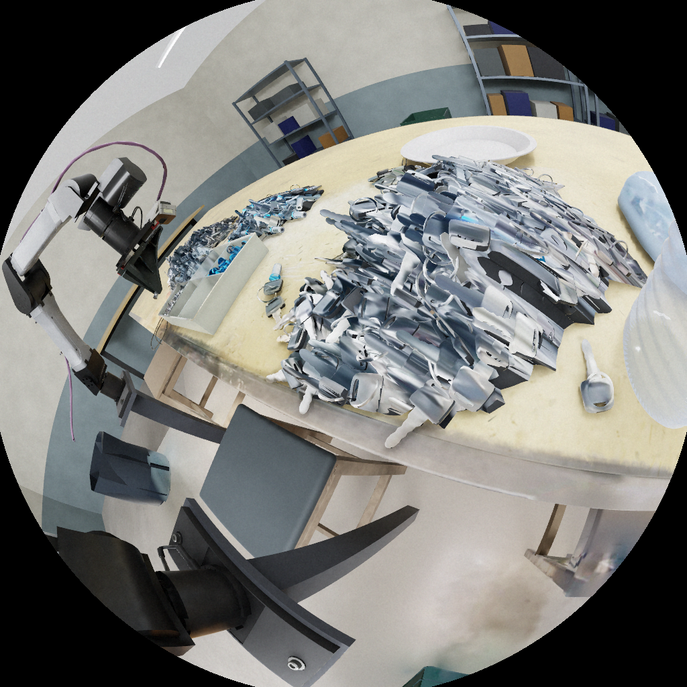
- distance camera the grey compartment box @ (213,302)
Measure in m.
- 0.325 m.
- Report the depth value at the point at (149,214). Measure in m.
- 0.310 m.
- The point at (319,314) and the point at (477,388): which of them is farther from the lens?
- The point at (319,314).
